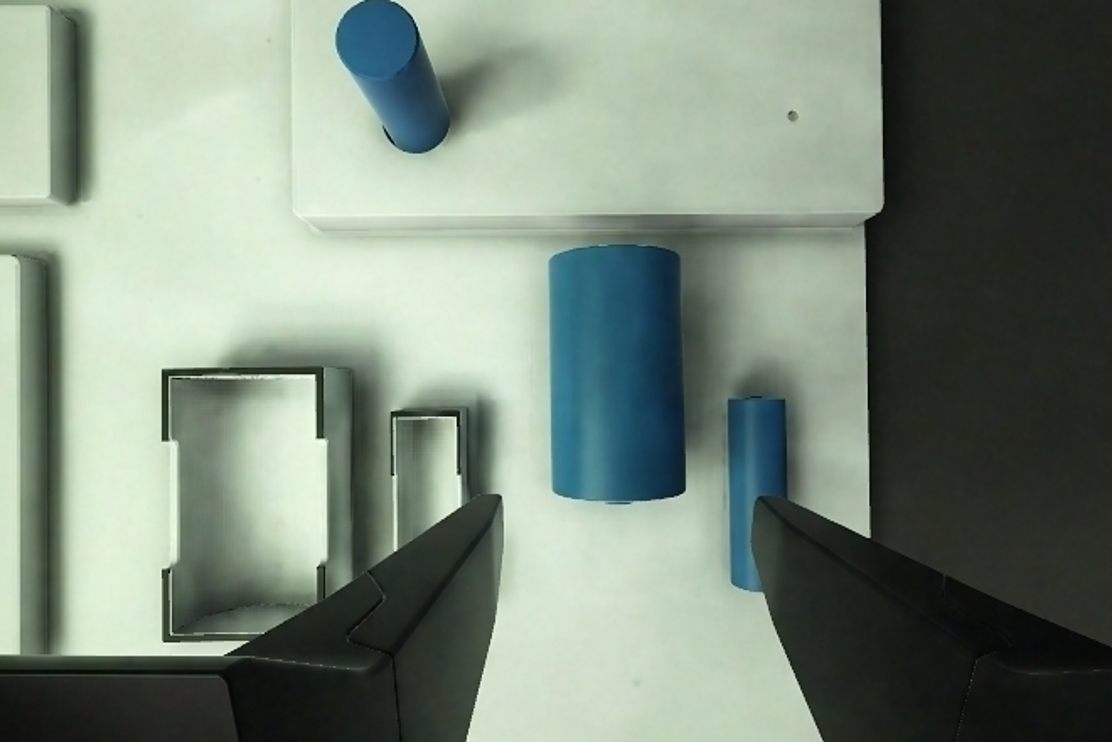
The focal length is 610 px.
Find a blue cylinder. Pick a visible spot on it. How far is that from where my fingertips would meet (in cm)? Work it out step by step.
Where the fingertips would meet: at (628, 525), depth ≈ 10.9 cm
Blue cylinder: at (415, 127), depth ≈ 14.1 cm
Forward = object depth - fingertip depth = 14.1 - 10.9 = 3.2 cm
Right of the fingertips ≈ -4.6 cm
Down from the fingertips ≈ -8.4 cm
Straight-line distance = √(forward² + right² + down²) = √(3.2² + (-4.6)² + (-8.4)²) = 10.1 cm
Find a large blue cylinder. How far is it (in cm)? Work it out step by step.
Pixel: (598, 417)
Edges: (614, 244), (619, 503)
Size in pixels = √((619 - 614)² + (503 - 244)²) = 259 px
Real size ≈ 5.8 cm
Distance from the camera = focal length · real size / size in pixels = 610 · 5.8 / 259 = 13.7 cm
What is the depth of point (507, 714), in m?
0.167
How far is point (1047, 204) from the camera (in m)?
0.178
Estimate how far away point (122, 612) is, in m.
0.166
